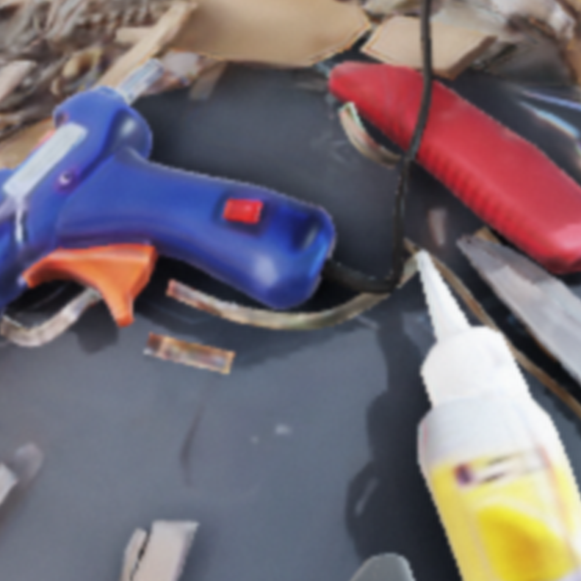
Q: From this vantage point, how far off is the blue hot glue gun located at [76, 172] (centimetres)? Round it. Leave out the unit.
A: 19
Q: Find the distance between the spot at [504, 551] and the camera. I need it in centimetres. Round it. Leave out the unit.
A: 13
Q: Range to the spot at [51, 330] (centimetres)? Round it. Leave out the unit.
A: 19
Q: Is the spot at [172, 78] or is the spot at [53, 300] the farther one from the camera?
A: spot at [172, 78]
Q: From this vantage point, how far off is the spot at [95, 352] (centimetres)? Round it. Leave out the unit.
A: 19
Q: Now find how far the blue hot glue gun located at [76, 172] is from the spot at [51, 330]. I need it in centimetres. Round it. Leave out the unit.
A: 5
Q: Estimate the camera's range to the spot at [242, 272]. I need it in centimetres. Round it. Leave out the unit.
A: 18
